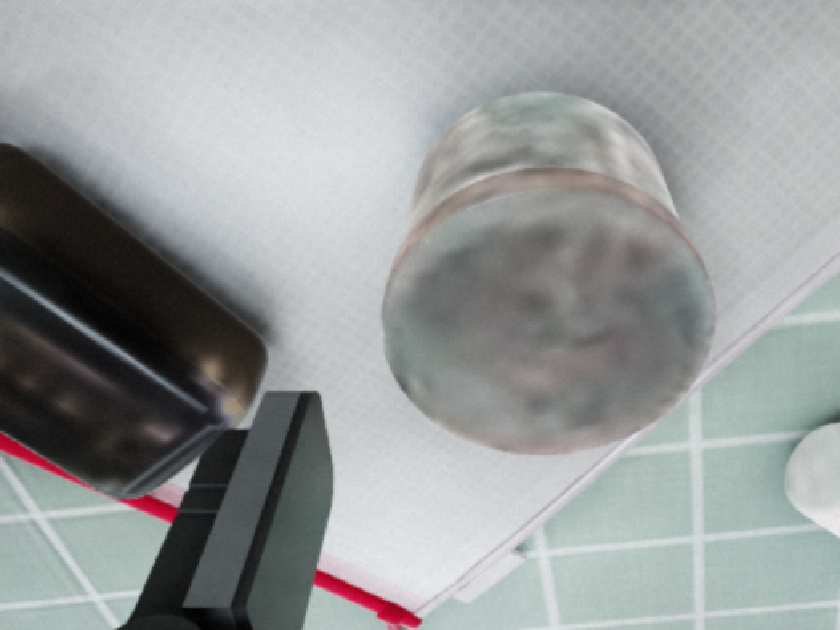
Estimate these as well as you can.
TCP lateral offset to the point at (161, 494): 0.110 meters to the left.
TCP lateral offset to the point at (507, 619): 0.014 meters to the left.
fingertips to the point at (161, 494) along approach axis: 0.066 meters.
